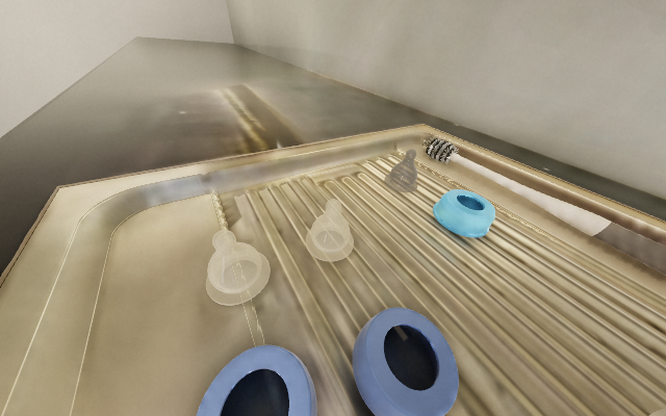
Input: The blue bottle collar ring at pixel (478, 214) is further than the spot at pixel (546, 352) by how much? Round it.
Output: 0.05 meters
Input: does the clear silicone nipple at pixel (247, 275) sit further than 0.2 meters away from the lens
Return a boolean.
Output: false
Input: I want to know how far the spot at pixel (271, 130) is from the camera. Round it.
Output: 0.28 meters
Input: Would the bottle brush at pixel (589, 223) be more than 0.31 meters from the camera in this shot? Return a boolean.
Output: false
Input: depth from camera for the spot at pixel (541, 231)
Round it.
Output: 0.19 meters
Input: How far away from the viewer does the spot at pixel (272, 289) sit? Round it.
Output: 0.13 meters
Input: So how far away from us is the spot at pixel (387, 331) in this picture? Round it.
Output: 0.09 meters
